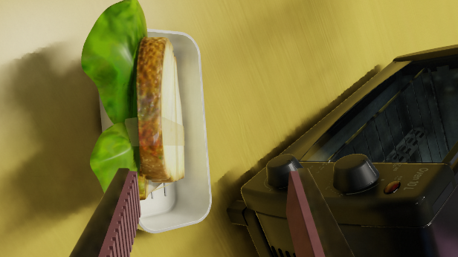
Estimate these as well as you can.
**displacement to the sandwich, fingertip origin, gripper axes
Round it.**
Left: 2 inches; up: 0 inches; forward: 4 inches

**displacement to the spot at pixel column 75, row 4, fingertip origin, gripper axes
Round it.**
Left: 4 inches; up: 1 inch; forward: 9 inches

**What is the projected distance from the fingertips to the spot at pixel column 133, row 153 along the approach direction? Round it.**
4 inches

